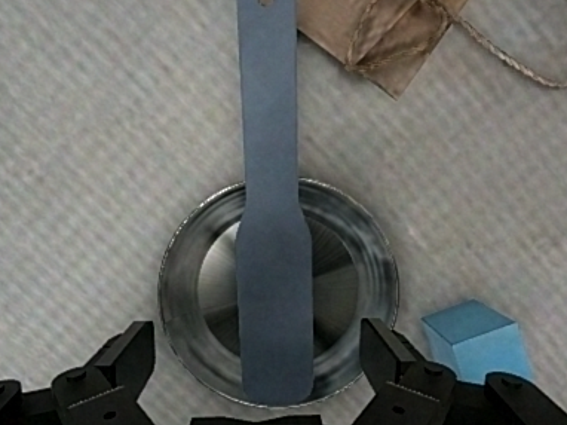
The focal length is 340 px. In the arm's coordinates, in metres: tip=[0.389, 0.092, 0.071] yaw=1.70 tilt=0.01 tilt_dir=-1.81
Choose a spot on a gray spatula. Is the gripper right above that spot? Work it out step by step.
Gray spatula: at (273, 242)
Going straight down, the gripper lands at: (258, 314)
Offset right in the image ~ 0.008 m
Offset up in the image ~ 0.035 m
Image right, in the arm's axes = (cos(yaw), sin(yaw)) = (cos(1.70), sin(1.70)) = (-0.129, 0.992)
Image up, in the arm's axes = (-sin(yaw), cos(yaw)) = (-0.992, -0.129)
Move = offset right * image right + offset up * image up = 0.008 * (-0.129, 0.992) + 0.035 * (-0.992, -0.129) = (-0.036, 0.003) m
Goal = tip + move = (0.389, 0.092) + (-0.036, 0.003) = (0.353, 0.095) m
Length of the move = sqrt((-0.036)**2 + 0.003**2) = 0.036 m
Lined up (within 0.02 m)? 0.036 >= 0.02, so no
